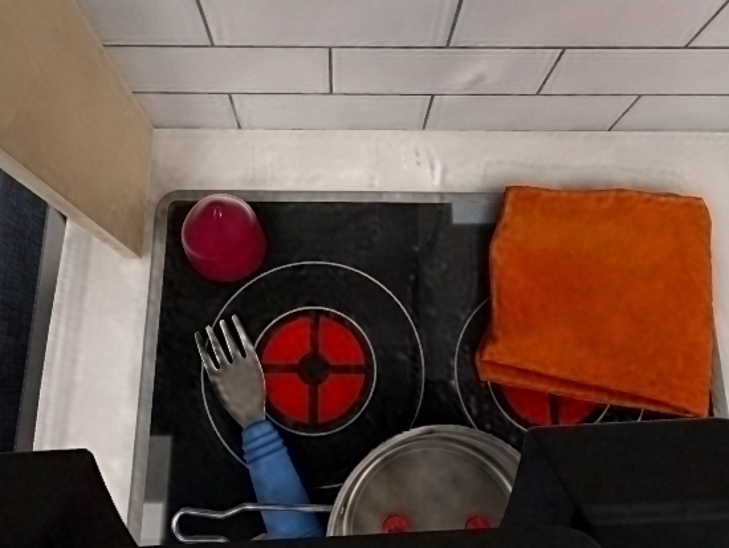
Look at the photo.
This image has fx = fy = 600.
What depth does the camera see the blue handled fork at x=237, y=388 at? Measure in cm. No need to be exact. Just the number. 28
how wide is the orange folded cloth, more than 15 centimetres? Yes or no? no
What depth would a depth sensor at the camera report for the orange folded cloth? Measure in cm. No need to be exact. Just the number. 29
